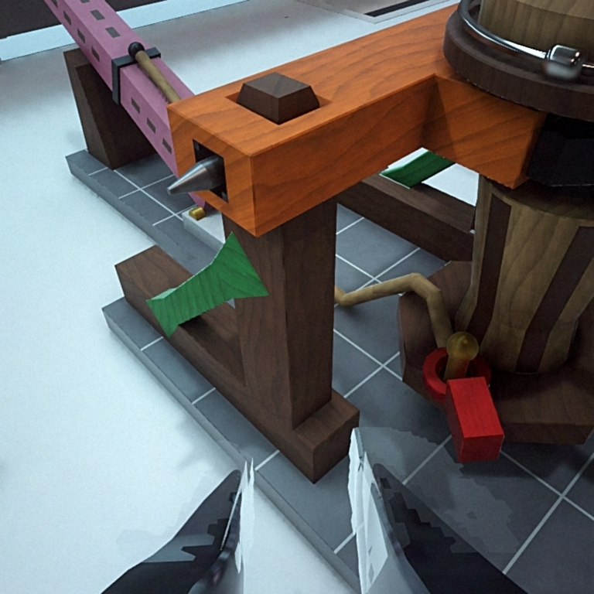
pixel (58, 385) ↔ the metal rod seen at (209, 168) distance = 0.14m
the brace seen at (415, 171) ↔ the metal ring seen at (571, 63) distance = 0.15m
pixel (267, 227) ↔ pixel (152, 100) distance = 0.17m
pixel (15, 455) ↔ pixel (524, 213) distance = 0.17m
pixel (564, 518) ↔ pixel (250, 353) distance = 0.09m
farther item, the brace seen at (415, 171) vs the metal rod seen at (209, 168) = The brace
